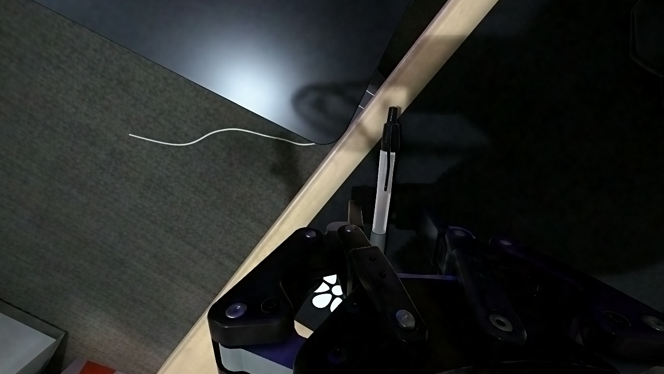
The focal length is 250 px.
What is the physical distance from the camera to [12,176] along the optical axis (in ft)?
3.438

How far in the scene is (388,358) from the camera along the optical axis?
6.3cm

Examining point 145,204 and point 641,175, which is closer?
point 641,175

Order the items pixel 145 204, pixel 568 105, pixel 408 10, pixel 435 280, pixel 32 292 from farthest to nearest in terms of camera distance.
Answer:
1. pixel 32 292
2. pixel 145 204
3. pixel 408 10
4. pixel 568 105
5. pixel 435 280

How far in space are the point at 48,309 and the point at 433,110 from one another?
6.288ft

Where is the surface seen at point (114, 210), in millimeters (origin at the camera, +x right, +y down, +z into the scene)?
(-886, 97, 1072)

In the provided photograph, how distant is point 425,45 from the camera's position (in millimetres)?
156

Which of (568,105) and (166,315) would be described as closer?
(568,105)

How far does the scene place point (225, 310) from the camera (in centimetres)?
7.4

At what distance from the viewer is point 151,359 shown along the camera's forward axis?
1.347 metres

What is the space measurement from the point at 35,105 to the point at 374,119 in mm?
1355

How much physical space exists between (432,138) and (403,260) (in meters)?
0.097

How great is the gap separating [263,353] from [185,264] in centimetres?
127.0

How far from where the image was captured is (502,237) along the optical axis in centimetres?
11.6

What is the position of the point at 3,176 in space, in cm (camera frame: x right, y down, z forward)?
(-128.8, -4.2, 104.9)

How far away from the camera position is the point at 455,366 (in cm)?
6.1

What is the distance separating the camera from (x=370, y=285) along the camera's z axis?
80 millimetres

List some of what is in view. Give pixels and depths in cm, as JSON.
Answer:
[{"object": "pen", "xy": [380, 218], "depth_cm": 17.9}]
